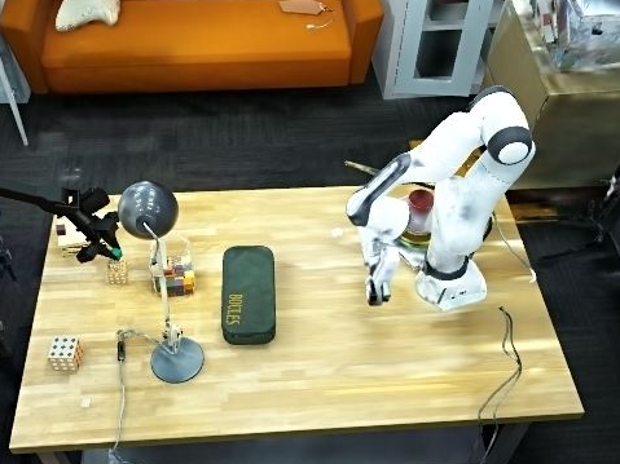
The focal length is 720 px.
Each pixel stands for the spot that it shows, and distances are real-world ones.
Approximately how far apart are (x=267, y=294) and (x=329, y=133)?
1.84 m

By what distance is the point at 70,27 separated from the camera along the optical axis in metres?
3.63

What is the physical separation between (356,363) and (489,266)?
1.900 feet

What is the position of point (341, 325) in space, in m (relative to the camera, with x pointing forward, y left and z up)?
(2.149, -0.093, -0.279)

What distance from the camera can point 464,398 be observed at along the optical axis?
6.569ft

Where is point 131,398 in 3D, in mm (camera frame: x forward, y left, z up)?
(1962, 491, -459)

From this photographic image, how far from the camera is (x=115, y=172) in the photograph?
3556mm

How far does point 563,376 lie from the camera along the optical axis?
206.1cm

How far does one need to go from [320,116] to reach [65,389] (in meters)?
2.31

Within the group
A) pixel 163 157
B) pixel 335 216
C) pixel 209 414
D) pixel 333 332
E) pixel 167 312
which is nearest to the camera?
pixel 167 312

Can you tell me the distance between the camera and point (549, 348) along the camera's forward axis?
6.965 ft

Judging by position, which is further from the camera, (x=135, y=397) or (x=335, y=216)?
(x=335, y=216)

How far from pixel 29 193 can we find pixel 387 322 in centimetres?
108.9

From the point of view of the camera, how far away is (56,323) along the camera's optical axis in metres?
2.11

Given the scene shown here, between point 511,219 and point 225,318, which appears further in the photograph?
point 511,219

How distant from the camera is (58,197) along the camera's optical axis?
1981 millimetres

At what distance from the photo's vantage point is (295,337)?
2112mm

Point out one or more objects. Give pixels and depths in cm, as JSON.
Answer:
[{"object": "desk lamp", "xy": [145, 212], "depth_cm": 174.2}, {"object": "dark green case", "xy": [250, 319], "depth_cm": 206.2}]
